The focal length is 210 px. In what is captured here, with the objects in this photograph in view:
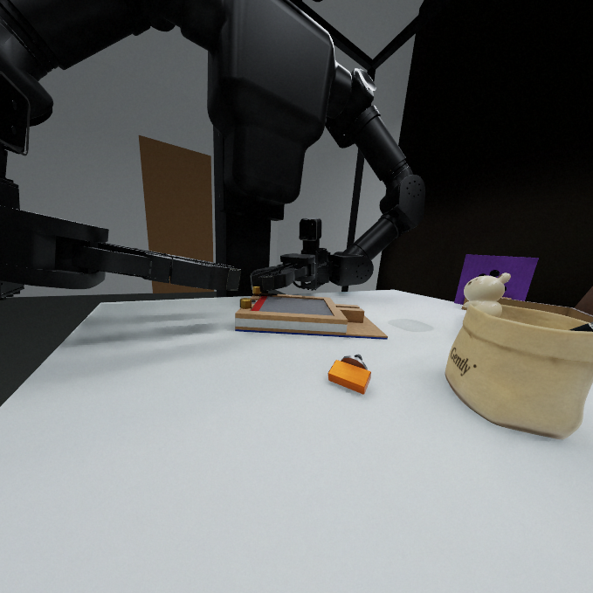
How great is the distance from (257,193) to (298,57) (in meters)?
0.277

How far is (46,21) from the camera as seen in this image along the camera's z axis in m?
0.320

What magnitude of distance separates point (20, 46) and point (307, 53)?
0.465 m

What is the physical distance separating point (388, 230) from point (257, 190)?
1.212ft

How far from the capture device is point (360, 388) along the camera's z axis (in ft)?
0.533

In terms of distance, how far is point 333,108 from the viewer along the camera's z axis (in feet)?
1.902

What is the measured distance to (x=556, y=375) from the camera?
0.401 feet

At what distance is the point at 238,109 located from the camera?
461 mm

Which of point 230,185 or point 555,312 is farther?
point 230,185

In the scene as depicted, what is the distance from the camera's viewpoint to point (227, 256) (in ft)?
2.256

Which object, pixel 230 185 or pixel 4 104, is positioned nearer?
pixel 4 104

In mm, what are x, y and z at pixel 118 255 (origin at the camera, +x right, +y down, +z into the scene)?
(-158, -36, 196)

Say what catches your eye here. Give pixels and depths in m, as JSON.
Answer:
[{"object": "knob", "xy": [352, 366], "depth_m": 0.179}, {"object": "wooden-framed board", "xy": [343, 318], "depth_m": 0.283}, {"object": "tan container", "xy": [486, 369], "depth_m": 0.145}]

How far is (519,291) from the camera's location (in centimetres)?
46.0

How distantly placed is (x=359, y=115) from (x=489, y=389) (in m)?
0.716

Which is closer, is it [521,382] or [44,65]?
[521,382]

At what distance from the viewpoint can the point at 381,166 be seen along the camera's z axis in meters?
0.620

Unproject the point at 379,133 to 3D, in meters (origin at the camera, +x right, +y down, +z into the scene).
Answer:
(0.229, -0.448, 0.593)
